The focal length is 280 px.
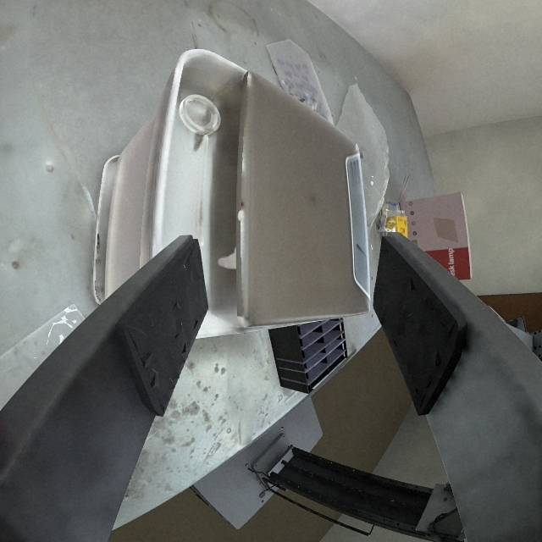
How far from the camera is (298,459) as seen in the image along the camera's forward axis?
80.7cm

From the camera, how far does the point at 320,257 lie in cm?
16.9

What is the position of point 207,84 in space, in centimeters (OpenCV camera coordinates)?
(-3.9, -11.5, 14.4)

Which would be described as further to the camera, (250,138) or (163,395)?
(250,138)

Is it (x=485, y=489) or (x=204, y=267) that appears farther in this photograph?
(x=204, y=267)

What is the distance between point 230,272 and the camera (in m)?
0.165

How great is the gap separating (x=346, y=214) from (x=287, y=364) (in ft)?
0.766

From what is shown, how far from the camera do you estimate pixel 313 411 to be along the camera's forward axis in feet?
3.313

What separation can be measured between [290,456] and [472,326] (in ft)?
3.288

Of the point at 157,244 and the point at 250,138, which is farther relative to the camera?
the point at 250,138

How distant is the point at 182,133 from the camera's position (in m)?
0.143

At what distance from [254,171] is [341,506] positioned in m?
0.827

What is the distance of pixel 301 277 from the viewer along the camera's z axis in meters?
0.155

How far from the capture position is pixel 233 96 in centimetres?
15.9

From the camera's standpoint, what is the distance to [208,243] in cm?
15.4

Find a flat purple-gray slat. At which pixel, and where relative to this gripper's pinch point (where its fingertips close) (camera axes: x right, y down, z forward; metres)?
(309,351), offset (0.046, 0.107, 0.286)

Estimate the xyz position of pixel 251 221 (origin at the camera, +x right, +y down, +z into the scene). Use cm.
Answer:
(-0.9, -2.4, 13.3)

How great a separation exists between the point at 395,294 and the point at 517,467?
49mm
